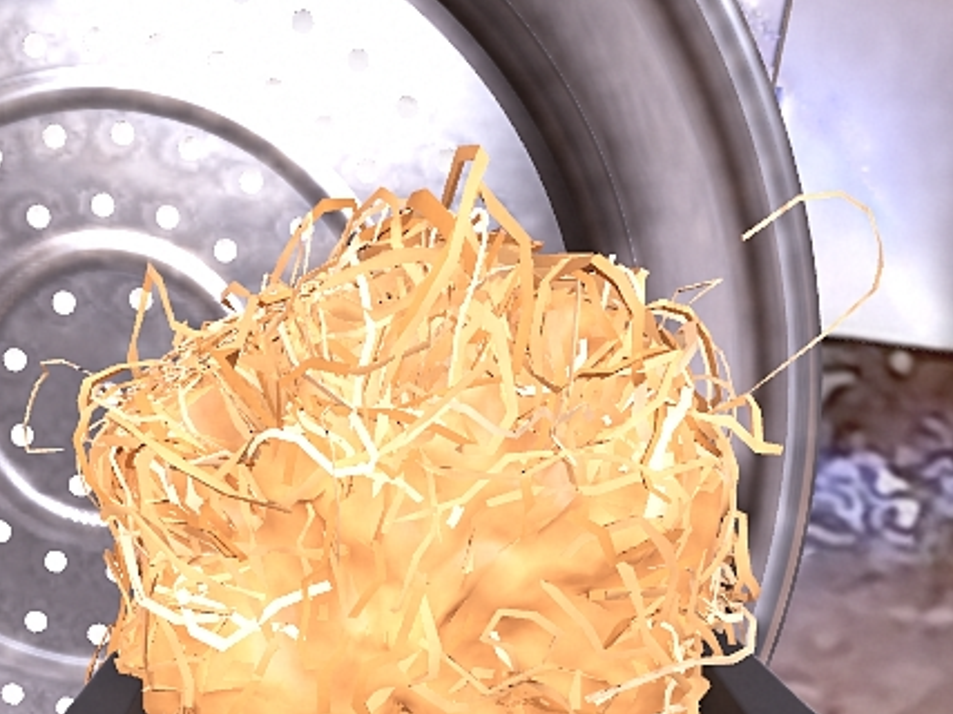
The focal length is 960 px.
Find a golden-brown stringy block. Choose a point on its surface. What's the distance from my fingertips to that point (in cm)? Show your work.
Where the fingertips would meet: at (412, 611), depth ≈ 13.6 cm
Golden-brown stringy block: at (456, 594), depth ≈ 10.1 cm
Ahead = object depth − fingertip depth = 10.1 − 13.6 = -3.5 cm
Right of the fingertips ≈ 0.3 cm
Down from the fingertips ≈ -0.7 cm
Total distance = √(ahead² + right² + down²) = √((-3.5)² + 0.3² + (-0.7)²) = 3.6 cm
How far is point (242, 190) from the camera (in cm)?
25.1
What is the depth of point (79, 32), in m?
0.24
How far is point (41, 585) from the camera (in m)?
0.27
